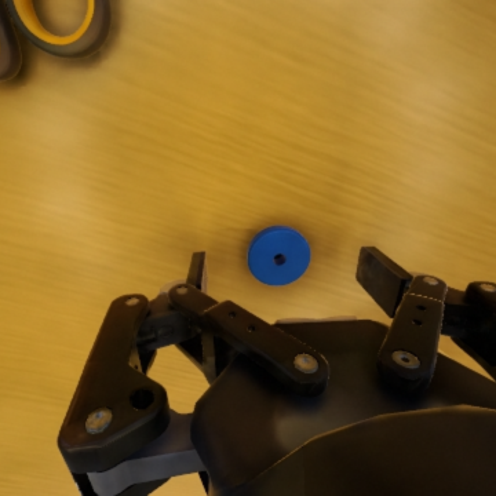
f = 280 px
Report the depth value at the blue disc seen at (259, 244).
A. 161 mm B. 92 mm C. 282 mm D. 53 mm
A.
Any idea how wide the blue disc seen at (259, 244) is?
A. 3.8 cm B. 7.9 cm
A.
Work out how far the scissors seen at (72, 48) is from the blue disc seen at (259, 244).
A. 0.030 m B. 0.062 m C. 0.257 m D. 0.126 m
D.
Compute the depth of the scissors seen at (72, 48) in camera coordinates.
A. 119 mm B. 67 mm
A.
